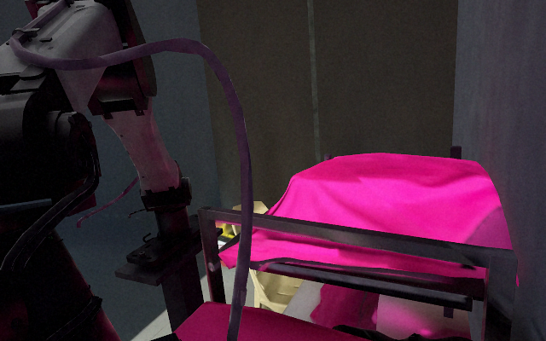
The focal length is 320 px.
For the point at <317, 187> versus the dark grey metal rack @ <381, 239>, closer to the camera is the dark grey metal rack @ <381, 239>.
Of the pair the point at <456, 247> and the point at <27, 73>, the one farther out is the point at <456, 247>.
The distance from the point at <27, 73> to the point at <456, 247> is 0.378 m.
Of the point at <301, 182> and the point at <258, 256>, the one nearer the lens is the point at <258, 256>.
